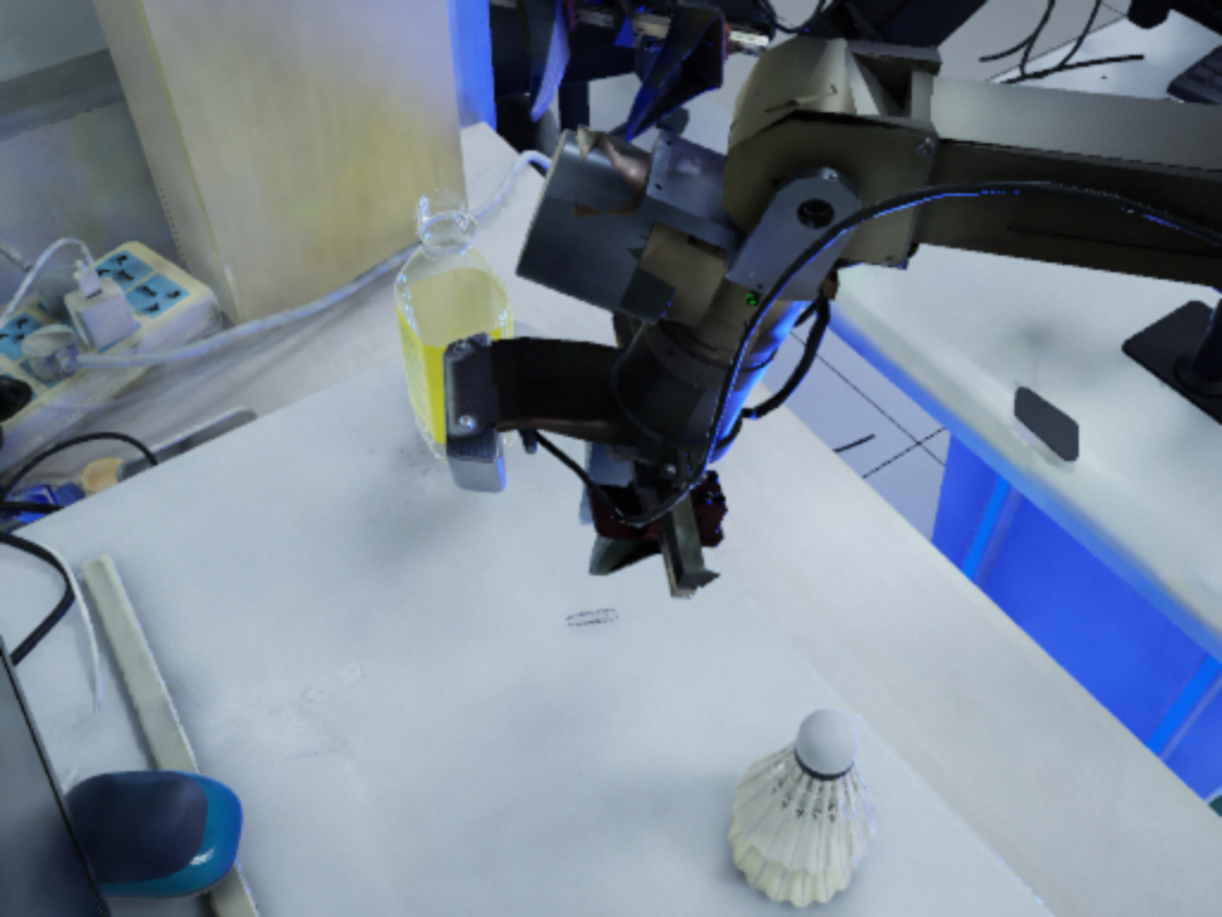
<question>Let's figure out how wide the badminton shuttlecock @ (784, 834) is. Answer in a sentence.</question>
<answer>The badminton shuttlecock @ (784, 834) is roughly 6.2 cm across.</answer>
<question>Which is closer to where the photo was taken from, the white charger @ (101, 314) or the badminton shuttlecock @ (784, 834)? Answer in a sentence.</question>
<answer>Out of the white charger @ (101, 314) and the badminton shuttlecock @ (784, 834), closest to the camera is the badminton shuttlecock.</answer>
